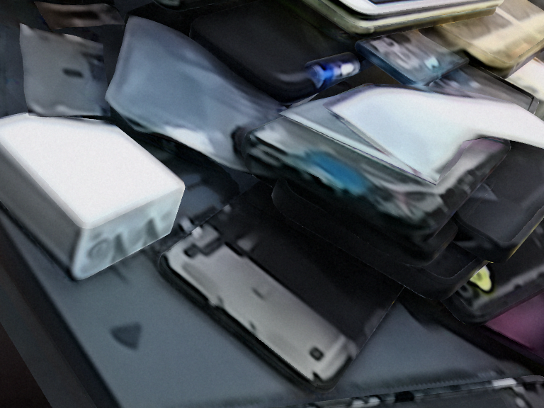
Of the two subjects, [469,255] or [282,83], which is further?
[282,83]

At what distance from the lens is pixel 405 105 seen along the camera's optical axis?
247 millimetres

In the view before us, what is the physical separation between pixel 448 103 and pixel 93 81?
14.0 cm

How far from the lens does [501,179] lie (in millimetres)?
249

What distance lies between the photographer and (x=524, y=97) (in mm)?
317

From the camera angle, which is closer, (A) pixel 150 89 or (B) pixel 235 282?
(B) pixel 235 282

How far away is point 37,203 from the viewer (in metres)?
0.186

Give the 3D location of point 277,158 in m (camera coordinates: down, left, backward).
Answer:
(-0.015, -0.002, -0.214)

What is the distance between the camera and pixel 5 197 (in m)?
0.200

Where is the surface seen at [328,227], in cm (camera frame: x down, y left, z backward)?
(0.7, -1.8, -20.4)

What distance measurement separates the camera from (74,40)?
0.251 m

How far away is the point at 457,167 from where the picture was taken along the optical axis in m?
0.230

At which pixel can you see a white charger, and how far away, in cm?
(95, 222), 17.8 cm

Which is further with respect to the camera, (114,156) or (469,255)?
(469,255)

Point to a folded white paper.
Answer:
(400, 122)

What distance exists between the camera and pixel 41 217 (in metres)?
0.188

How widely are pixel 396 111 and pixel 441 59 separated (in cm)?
9.4

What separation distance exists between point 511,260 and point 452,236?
0.045 m

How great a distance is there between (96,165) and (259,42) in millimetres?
112
